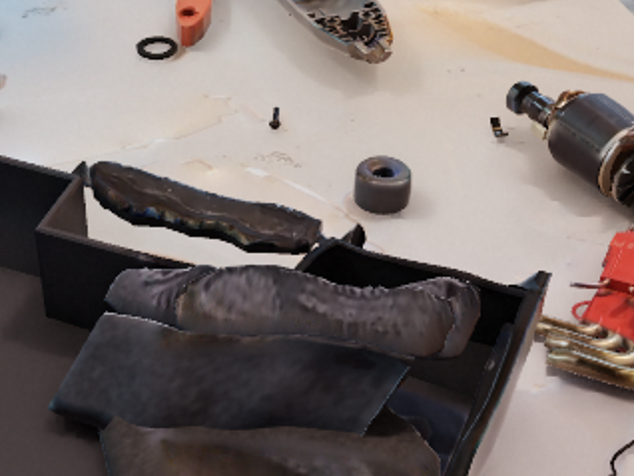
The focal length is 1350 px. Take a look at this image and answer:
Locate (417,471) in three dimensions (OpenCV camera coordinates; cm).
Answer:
(3.5, 8.1, 47.1)

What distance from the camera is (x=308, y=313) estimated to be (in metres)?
0.479

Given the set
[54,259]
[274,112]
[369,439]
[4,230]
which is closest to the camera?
[369,439]

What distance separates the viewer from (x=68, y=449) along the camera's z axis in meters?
0.496

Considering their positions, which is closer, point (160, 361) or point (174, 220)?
point (160, 361)

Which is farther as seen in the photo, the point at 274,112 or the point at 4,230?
the point at 274,112

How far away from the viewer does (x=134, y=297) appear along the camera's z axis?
0.500m

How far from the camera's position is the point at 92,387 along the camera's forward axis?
1.627 feet

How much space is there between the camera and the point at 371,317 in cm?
47.6

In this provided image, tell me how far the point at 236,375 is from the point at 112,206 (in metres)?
0.106

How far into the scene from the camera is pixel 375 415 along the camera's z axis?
0.477 metres

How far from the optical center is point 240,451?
478 millimetres

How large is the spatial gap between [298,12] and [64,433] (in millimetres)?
309

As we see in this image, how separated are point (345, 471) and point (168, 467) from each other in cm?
6.2

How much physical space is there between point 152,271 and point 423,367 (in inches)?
4.40

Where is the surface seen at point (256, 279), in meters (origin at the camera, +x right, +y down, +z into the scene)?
(-0.022, 0.015, 0.488)

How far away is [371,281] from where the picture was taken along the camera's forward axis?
1.724 feet
